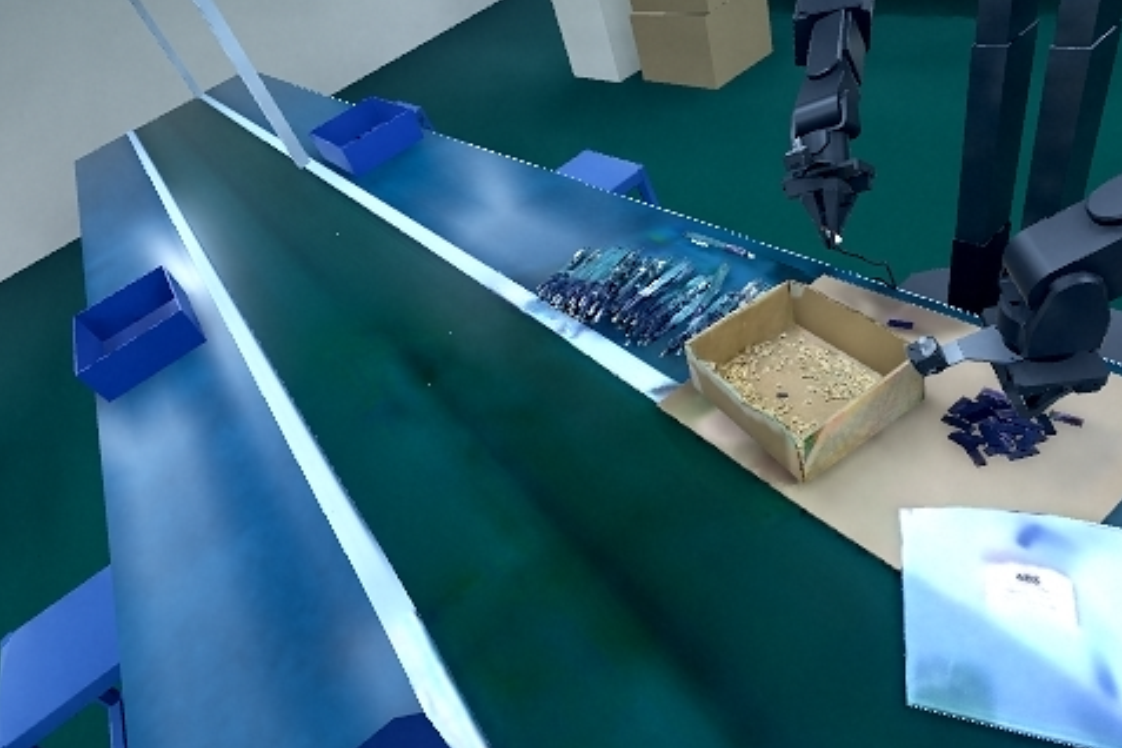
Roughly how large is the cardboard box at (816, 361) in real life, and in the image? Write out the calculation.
True size ≈ 19.6 cm
Edge pixels: (734, 420), (876, 319)
Size in pixels = √((876 - 734)² + (420 - 319)²) = 174 px
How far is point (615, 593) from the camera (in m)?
0.697
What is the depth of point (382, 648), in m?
0.742
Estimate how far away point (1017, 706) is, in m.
0.509
